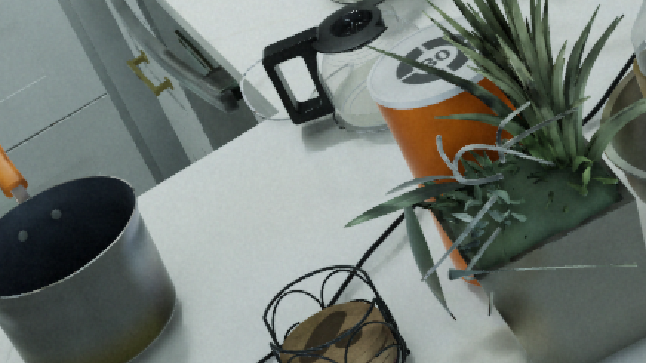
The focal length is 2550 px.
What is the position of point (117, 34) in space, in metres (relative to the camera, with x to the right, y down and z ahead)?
(-0.341, -0.244, 4.225)

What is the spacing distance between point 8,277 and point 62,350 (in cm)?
14.1

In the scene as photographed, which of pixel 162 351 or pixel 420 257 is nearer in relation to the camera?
pixel 420 257

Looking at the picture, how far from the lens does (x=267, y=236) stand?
8.592 feet

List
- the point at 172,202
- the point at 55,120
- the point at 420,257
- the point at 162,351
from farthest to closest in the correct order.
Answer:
the point at 55,120 → the point at 172,202 → the point at 162,351 → the point at 420,257

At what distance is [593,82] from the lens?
2.61 m

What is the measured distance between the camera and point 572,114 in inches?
83.56

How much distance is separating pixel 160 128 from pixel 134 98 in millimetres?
75

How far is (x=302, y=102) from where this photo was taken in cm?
276.4

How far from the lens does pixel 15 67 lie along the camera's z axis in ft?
13.67

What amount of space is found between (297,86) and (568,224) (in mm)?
770

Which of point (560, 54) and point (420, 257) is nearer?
point (560, 54)

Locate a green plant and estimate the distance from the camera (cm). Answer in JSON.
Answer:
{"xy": [520, 221], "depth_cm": 213.9}

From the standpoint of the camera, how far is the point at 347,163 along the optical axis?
2673 millimetres

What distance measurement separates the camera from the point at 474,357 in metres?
2.30

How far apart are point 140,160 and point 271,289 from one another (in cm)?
179.9

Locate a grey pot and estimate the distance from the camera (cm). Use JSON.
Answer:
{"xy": [49, 291], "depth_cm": 245.1}

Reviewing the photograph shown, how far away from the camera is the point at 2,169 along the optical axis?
104.07 inches

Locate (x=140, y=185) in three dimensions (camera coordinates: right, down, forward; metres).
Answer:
(-0.311, 0.008, 4.324)
